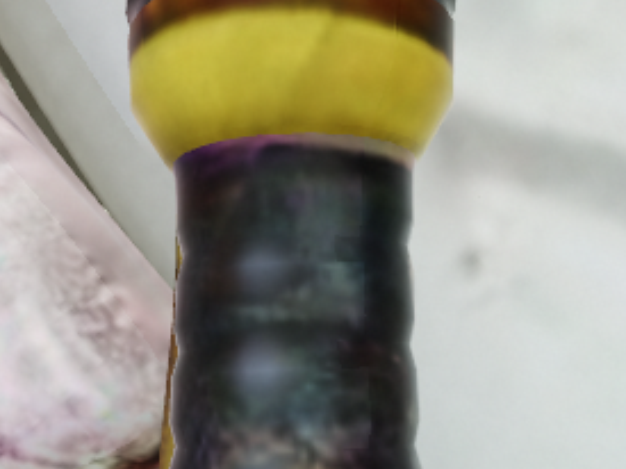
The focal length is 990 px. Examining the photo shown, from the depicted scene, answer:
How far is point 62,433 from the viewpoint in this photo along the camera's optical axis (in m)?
0.235

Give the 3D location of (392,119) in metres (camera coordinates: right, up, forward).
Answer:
(0.014, 0.020, 0.175)

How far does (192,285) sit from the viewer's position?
172mm

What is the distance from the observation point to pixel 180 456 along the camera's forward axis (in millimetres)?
166

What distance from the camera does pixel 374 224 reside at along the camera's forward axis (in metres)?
0.175

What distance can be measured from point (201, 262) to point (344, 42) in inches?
1.76

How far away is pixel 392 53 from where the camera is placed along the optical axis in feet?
0.554

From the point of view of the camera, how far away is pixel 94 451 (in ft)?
0.785

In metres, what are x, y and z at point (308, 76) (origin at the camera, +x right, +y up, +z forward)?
(-0.001, 0.026, 0.164)

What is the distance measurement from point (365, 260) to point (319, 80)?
1.25 inches

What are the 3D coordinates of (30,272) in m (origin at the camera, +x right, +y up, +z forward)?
(-0.070, -0.010, 0.246)

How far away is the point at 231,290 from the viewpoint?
16.7 cm

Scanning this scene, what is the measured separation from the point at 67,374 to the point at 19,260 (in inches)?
1.31

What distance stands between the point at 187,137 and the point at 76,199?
112 millimetres

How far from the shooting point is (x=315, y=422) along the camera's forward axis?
0.160m

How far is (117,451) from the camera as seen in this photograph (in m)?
0.242
